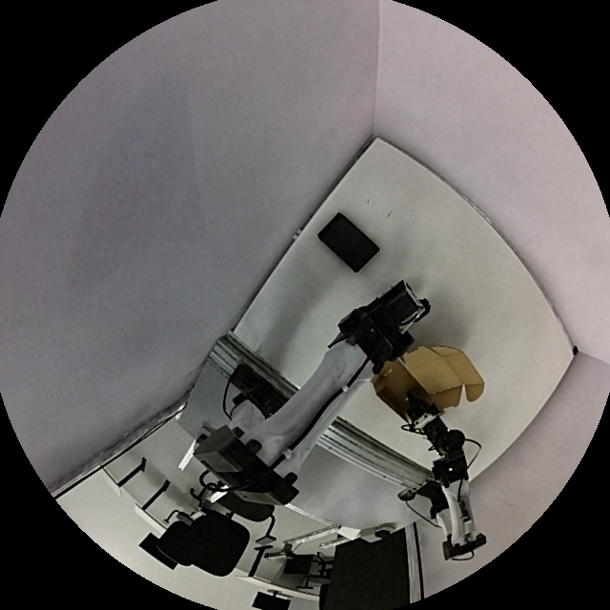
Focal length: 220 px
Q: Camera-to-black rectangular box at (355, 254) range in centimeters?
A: 48.9 centimeters or so.
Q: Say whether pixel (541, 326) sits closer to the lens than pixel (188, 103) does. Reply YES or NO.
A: NO
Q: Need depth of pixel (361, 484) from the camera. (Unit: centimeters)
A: Around 57.0 centimeters.
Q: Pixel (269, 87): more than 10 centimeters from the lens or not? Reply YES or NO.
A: YES
